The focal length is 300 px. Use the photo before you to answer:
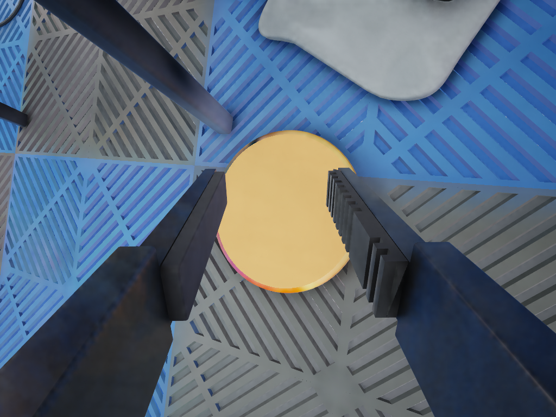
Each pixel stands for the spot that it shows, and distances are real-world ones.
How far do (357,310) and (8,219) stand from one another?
0.603 meters

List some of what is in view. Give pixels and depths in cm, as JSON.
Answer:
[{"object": "dark chair", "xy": [164, 73], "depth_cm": 24.4}]

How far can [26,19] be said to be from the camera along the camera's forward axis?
52.9 cm

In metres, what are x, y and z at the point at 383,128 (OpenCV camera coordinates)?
(0.096, -0.073, 0.272)

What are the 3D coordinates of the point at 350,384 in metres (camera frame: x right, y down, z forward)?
(0.066, 0.161, 0.274)

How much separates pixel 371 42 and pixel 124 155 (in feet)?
1.101

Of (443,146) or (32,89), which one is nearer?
(443,146)

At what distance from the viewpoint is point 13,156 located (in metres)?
0.527

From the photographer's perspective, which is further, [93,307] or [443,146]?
[443,146]

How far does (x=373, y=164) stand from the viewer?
0.274 meters

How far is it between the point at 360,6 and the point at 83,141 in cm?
41.8

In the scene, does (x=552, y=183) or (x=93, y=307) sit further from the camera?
(x=552, y=183)

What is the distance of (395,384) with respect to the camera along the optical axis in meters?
0.259

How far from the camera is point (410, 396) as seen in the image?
9.97 inches

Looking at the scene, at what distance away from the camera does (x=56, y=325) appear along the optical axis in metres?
0.031

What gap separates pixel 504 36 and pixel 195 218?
300 mm

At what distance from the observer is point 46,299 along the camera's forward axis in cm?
47.5

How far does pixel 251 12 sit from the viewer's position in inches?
13.25
